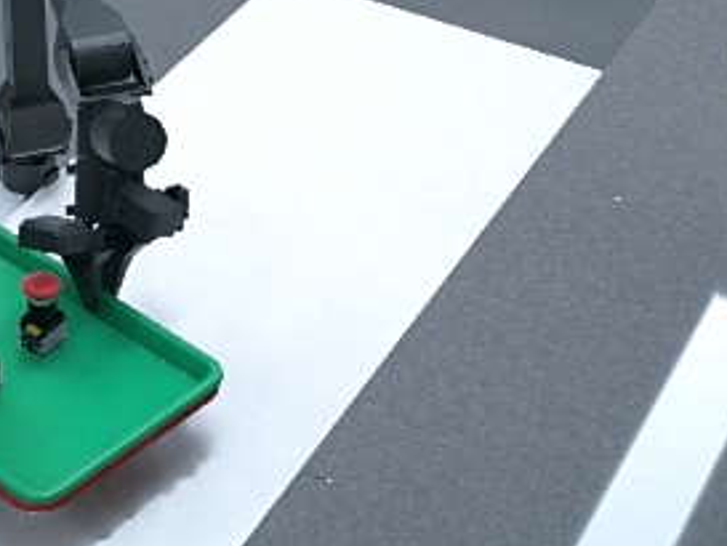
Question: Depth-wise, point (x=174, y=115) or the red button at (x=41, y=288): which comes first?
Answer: I'd say the red button at (x=41, y=288).

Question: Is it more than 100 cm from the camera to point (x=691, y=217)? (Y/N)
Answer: Y

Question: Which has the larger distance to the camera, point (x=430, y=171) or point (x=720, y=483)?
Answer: point (x=430, y=171)

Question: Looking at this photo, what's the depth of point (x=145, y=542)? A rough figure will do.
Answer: Close to 179 cm.

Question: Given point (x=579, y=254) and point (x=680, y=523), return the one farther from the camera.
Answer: Point (x=579, y=254), I'd say.

